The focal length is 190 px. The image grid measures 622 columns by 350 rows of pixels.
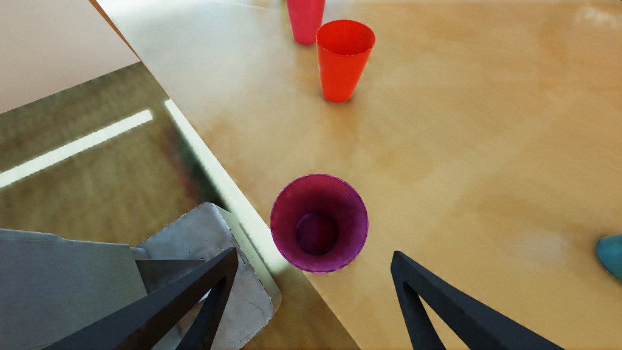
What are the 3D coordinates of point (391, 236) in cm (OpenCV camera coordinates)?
(9.6, 7.3, 22.3)

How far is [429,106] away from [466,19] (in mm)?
286

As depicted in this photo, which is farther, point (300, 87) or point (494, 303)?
point (300, 87)

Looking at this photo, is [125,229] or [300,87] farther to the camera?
[125,229]

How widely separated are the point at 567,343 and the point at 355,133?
0.308 metres

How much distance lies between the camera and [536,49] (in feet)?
1.196

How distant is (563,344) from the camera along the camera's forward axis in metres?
0.181

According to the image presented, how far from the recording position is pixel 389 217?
0.232 m

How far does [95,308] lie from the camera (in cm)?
27.4

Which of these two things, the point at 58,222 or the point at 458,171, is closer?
the point at 458,171

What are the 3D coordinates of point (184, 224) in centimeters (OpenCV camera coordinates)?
(-49.0, 19.2, 72.2)

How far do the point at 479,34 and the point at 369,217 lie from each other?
463 mm

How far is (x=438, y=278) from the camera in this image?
0.075 m

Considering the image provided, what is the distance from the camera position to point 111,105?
128.7 cm

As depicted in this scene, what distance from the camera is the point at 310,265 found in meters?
0.148

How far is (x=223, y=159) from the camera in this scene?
0.875 ft

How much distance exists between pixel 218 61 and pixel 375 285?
17.31 inches
